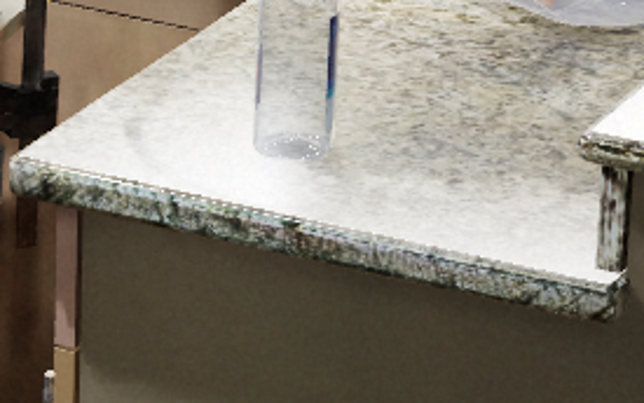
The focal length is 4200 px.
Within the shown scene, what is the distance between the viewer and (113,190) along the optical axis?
3207 millimetres

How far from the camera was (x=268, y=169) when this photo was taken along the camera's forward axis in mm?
3237

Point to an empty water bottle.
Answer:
[291, 132]

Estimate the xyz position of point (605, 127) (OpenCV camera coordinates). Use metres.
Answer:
(0.205, -0.053, 3.031)

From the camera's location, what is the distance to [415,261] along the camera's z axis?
3.11m

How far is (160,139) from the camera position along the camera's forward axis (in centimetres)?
328.6

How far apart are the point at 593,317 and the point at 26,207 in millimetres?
752

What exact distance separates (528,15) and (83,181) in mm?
534

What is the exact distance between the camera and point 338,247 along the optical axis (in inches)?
123.53

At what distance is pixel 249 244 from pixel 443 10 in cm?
48.7

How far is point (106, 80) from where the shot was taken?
3.89 m

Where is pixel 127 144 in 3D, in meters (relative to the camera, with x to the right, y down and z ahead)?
(-0.152, -0.045, 3.274)

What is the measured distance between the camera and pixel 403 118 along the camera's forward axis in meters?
3.35

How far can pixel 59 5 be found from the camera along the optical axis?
152.78 inches

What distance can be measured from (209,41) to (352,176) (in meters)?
0.31

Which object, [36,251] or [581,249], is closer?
[581,249]

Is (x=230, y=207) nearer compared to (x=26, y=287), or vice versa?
(x=230, y=207)

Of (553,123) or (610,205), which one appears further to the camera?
(553,123)
